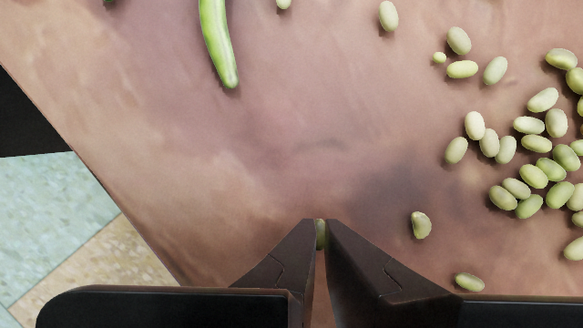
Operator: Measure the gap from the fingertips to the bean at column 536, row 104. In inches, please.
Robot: Approx. 3.9 inches.
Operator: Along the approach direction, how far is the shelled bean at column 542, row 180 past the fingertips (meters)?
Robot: Approx. 0.019 meters.
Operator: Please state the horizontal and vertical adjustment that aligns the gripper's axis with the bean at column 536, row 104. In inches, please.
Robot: Right by 3.4 inches, up by 1.7 inches.
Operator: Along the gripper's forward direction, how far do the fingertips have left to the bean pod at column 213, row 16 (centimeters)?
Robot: Approx. 2.7 centimeters.
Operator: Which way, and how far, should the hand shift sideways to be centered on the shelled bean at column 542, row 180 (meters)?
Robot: Right by 0.089 meters.
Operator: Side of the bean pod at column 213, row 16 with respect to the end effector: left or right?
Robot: Left.
